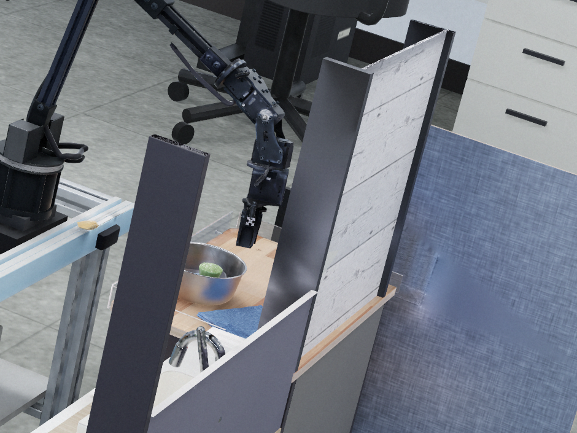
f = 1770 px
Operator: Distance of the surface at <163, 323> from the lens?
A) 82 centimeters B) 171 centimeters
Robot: B) 171 centimeters
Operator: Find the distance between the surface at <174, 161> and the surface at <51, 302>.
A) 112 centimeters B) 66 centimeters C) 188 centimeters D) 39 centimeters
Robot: C) 188 centimeters
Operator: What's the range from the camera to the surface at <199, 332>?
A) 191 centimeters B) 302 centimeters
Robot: A) 191 centimeters
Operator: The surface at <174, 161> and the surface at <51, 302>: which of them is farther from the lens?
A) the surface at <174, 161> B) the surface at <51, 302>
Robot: B) the surface at <51, 302>
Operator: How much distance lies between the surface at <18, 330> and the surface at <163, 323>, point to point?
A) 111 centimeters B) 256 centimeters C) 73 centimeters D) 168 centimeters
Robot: D) 168 centimeters
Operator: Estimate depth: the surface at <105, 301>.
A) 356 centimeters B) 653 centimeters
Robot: A) 356 centimeters
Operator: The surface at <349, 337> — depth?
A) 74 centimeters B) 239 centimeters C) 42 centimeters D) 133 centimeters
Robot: B) 239 centimeters
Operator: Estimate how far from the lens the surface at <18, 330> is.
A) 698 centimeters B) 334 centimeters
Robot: B) 334 centimeters
